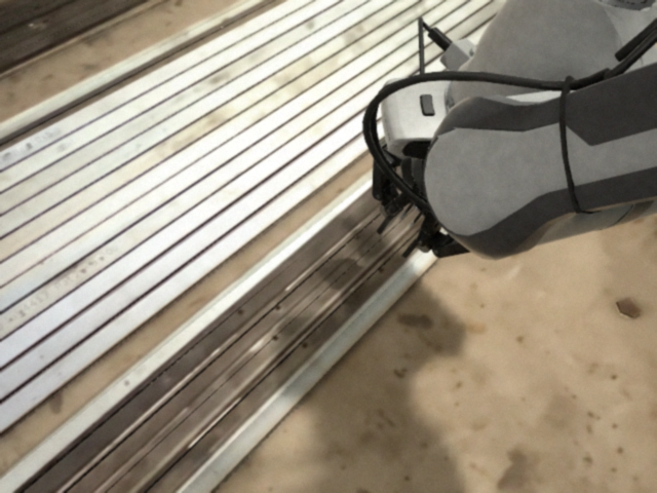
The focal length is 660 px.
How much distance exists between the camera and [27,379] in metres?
0.59

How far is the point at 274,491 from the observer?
2.021 ft

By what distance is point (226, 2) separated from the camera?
904 mm

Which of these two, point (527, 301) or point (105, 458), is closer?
point (105, 458)

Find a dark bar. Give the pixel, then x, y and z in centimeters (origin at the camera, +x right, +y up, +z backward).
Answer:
(146, 467), at (-16.2, -19.7, -58.4)

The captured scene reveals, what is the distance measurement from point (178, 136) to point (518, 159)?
1.638 feet

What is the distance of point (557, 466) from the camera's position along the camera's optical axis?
71.3 centimetres

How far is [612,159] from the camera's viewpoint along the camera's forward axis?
313 mm

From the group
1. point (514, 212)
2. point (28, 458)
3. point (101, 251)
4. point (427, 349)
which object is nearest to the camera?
point (514, 212)

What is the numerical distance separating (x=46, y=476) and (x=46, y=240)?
0.745ft

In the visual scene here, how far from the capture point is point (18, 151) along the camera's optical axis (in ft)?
2.29

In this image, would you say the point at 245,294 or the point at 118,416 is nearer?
the point at 118,416

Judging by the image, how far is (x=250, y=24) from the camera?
34.88 inches

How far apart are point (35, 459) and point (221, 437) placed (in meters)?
0.16

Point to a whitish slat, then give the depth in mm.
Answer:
(156, 116), 768 mm

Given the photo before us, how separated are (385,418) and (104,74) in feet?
1.69

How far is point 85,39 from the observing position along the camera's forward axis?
804mm

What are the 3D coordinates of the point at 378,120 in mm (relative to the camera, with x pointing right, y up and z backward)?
(66, 167, -874)

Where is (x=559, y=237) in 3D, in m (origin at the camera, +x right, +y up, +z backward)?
(0.144, 0.005, -0.409)
